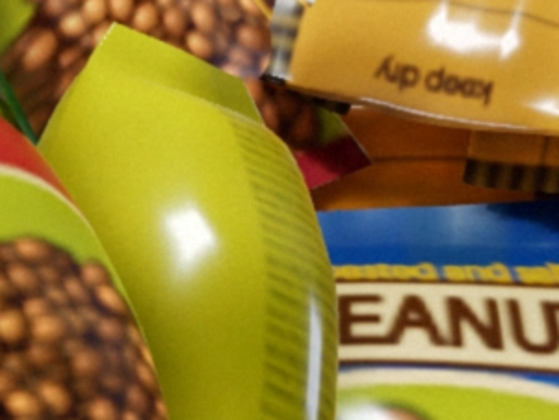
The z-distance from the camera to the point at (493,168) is 60 cm.
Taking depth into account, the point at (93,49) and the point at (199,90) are 2 cm apart.
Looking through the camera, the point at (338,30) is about 60 cm away.
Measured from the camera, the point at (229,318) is 55 cm away.
